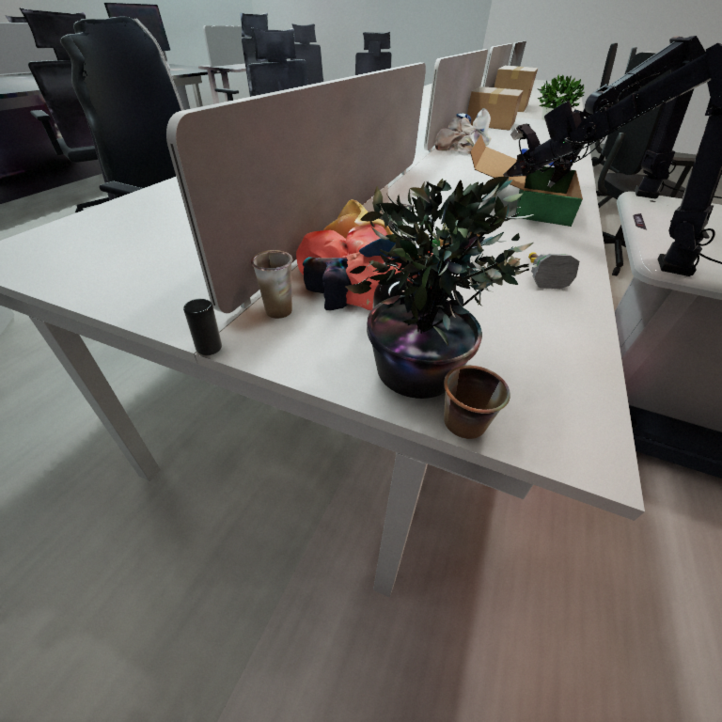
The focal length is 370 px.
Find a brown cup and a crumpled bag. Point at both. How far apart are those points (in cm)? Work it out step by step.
Brown cup: pixel (464, 414), depth ≈ 48.7 cm
Crumpled bag: pixel (461, 136), depth ≈ 169.5 cm
Offset across the image ≈ 113.6 cm
Depth offset = 169.5 − 48.7 = 120.8 cm
Distance = √(offset across the image² + depth offset²) = √(113.6² + 120.8²) = 165.8 cm
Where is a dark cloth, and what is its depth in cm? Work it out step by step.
Pixel: (329, 281)
Opposite edges: (327, 257), (327, 309)
Size in the image = 309 − 257 = 52 px
Physical size ≈ 10.5 cm
Depth = focal length × physical size / size in the image = 370 × 10.5 / 52 = 74.7 cm
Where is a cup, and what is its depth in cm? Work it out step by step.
Pixel: (280, 298)
Opposite edges: (271, 250), (271, 317)
Size in the image = 317 − 250 = 67 px
Physical size ≈ 12.6 cm
Depth = focal length × physical size / size in the image = 370 × 12.6 / 67 = 69.6 cm
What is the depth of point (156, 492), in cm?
123.8
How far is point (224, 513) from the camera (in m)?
1.192
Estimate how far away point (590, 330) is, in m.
0.731
